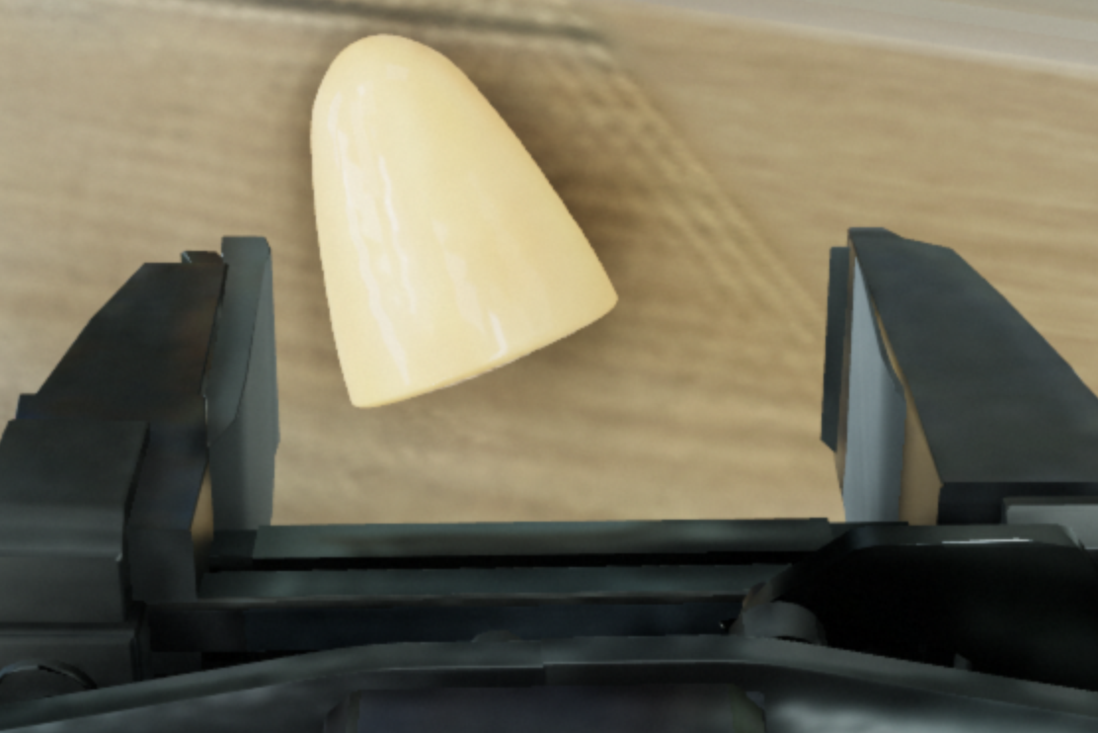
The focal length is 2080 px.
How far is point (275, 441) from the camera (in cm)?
19.7
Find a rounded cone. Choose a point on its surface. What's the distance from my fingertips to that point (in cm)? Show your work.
Where the fingertips would meet: at (549, 340), depth ≈ 19.7 cm
Rounded cone: at (467, 265), depth ≈ 25.2 cm
Forward = object depth − fingertip depth = 25.2 − 19.7 = 5.5 cm
Right of the fingertips ≈ -1.0 cm
Down from the fingertips ≈ -0.6 cm
Total distance = √(forward² + right² + down²) = √(5.5² + (-1.0)² + (-0.6)²) = 5.6 cm
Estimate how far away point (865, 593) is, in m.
0.141
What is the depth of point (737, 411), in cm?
29.0
